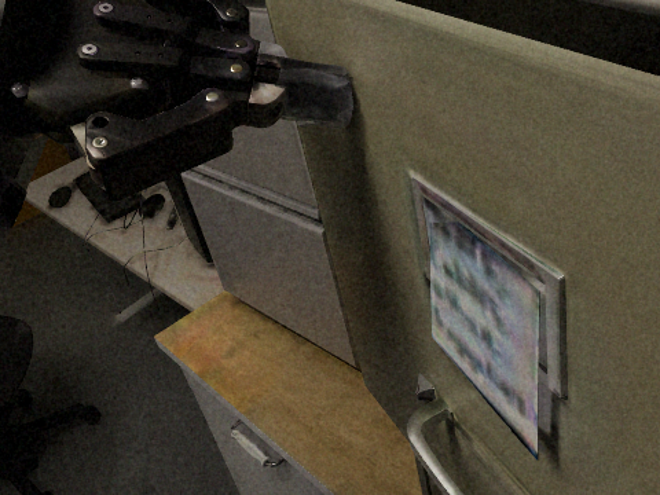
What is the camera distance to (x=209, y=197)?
1165 mm

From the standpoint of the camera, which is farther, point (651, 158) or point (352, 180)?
point (352, 180)

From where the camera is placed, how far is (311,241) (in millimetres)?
983

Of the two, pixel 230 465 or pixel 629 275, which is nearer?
pixel 629 275

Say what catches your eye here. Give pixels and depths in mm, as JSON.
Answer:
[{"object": "paper note", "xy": [479, 300], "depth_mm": 254}]

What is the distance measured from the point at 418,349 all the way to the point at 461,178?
0.143 m

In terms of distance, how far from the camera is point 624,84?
150 millimetres

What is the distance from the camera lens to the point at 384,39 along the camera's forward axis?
24.4cm

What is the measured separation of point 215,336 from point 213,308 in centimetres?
9.0

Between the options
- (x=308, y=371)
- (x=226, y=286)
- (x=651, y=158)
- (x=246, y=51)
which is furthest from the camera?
(x=226, y=286)

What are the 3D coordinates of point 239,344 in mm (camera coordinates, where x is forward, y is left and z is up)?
(1277, 170, -183)

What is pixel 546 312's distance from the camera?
8.51 inches

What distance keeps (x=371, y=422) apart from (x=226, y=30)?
0.852 meters

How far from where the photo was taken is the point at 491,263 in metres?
0.236

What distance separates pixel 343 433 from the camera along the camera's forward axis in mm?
1048

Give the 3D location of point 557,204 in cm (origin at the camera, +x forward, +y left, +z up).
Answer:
(19.0, -6.4, 1.2)

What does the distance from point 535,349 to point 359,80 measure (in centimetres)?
12.9

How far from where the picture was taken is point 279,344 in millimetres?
1253
